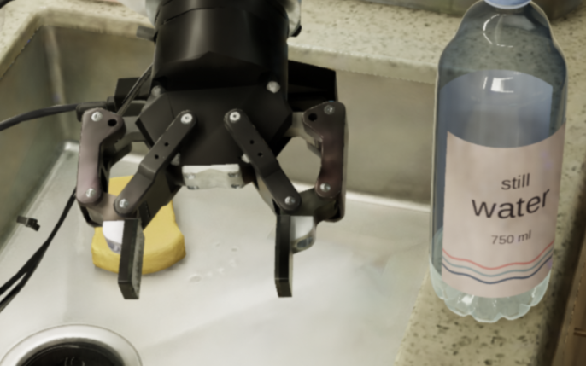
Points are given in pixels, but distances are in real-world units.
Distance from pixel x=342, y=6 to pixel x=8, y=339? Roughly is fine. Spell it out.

Thirty-nine centimetres.

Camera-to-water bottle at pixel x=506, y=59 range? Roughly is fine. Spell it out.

Ninety-four centimetres.

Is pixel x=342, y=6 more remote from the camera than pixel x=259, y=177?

Yes.

